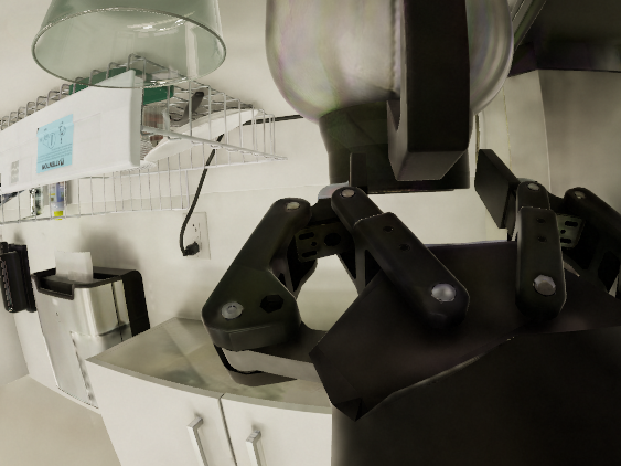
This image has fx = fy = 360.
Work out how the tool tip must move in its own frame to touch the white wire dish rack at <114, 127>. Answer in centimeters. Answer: You'd move 27.1cm to the left, 1.9cm down and 13.8cm forward.
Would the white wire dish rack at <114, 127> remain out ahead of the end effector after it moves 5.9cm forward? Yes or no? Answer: yes
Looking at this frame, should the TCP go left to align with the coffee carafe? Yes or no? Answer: yes
